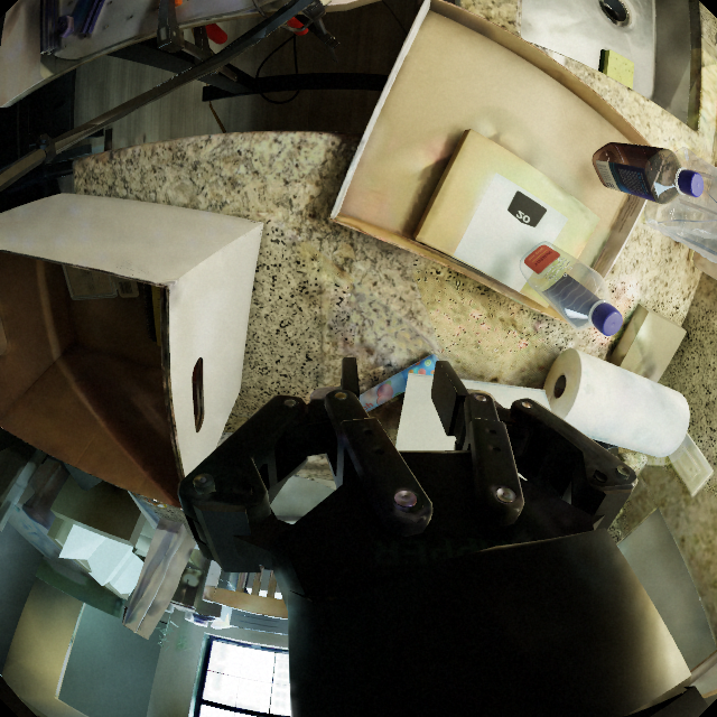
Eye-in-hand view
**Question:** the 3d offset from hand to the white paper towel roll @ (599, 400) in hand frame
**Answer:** 0.352 metres right; 0.149 metres down; 0.199 metres forward.

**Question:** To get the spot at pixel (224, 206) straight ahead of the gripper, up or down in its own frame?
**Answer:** Up.

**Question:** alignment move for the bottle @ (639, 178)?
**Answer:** 0.323 metres right; 0.168 metres up.

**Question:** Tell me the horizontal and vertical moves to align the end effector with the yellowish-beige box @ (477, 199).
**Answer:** 0.140 metres right; 0.110 metres up.

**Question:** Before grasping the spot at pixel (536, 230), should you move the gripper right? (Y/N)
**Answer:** Y.

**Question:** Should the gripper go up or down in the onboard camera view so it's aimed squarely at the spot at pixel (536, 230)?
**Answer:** Up.

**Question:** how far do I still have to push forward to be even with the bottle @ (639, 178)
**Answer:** 0.168 metres.

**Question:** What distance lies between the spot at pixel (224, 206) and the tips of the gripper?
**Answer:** 0.380 metres.

